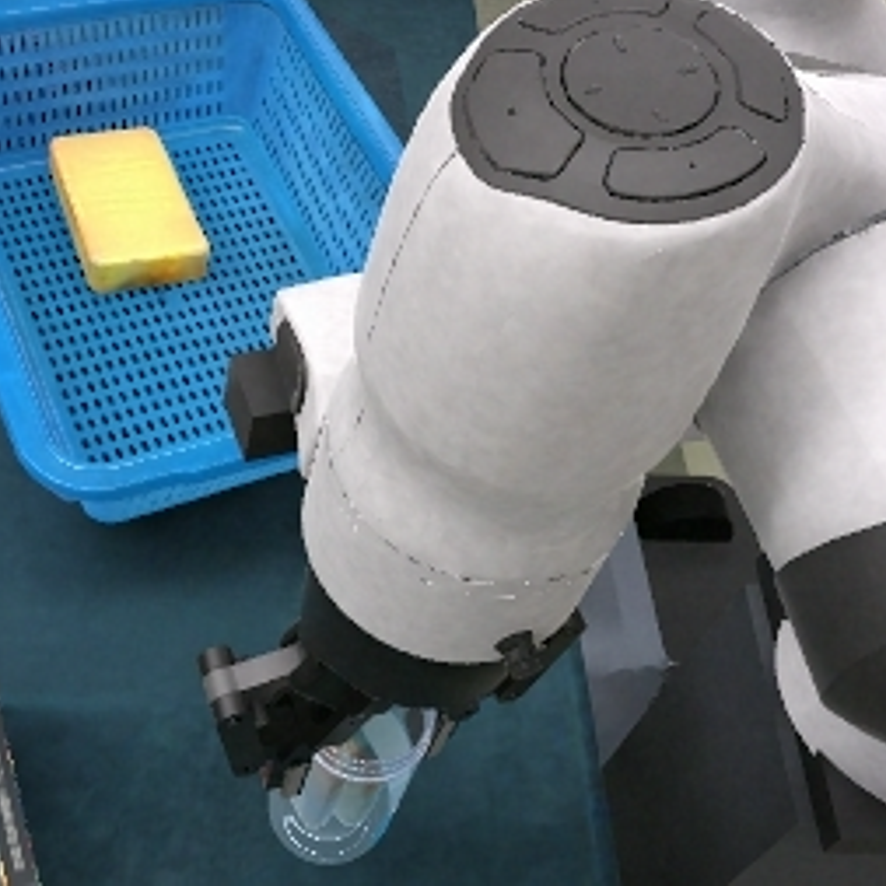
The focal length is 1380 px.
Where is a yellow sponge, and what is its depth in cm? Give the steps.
Position in the image: (117, 180)
Endpoints: (70, 228), (181, 191)
Apparent size = √((181 - 70)² + (228 - 191)²) = 117 px
Real size ≈ 7.1 cm
Distance = focal length · real size / apparent size = 1380 · 7.1 / 117 = 83.7 cm
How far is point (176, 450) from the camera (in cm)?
65.2
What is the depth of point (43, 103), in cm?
85.5
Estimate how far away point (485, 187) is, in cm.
27.0
